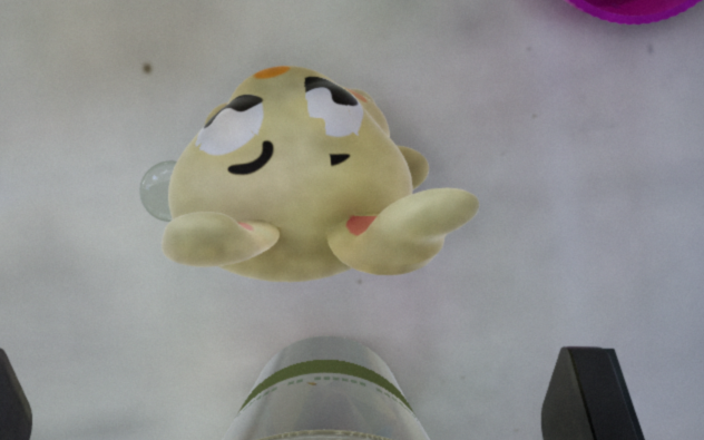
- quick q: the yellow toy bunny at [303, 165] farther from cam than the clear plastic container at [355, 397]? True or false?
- false
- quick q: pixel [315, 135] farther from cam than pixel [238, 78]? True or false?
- false
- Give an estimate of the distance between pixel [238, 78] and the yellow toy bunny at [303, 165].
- ~0.103 m
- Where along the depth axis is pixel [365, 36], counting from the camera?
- ~0.264 m
